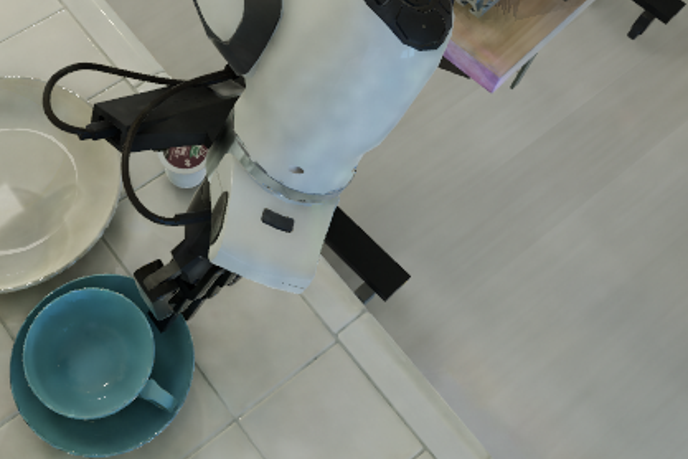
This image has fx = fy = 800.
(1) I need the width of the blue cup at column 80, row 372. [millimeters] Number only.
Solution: 102
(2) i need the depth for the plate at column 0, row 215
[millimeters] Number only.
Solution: 731
